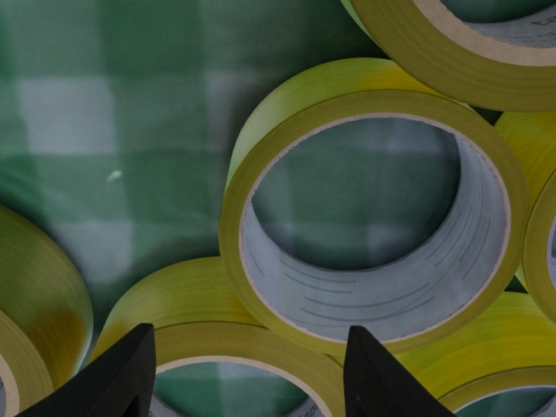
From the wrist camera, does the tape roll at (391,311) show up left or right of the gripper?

right

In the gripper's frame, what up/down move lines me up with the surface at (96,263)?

down 3.6 centimeters

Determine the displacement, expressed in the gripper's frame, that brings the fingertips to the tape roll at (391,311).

right 4.6 centimeters, then down 3.5 centimeters, then forward 5.6 centimeters

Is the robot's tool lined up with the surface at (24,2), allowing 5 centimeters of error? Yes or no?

no

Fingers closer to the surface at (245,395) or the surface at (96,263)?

the surface at (96,263)

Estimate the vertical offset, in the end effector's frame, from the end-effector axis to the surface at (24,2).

up 6.2 centimeters

